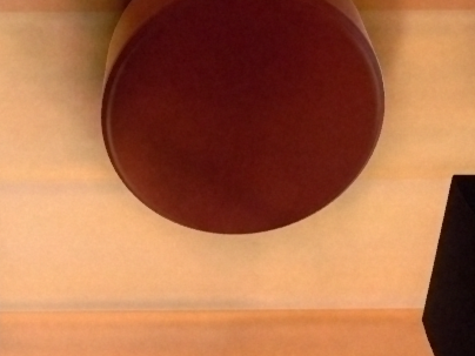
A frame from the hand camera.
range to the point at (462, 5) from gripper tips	57 mm
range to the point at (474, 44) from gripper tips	58 mm
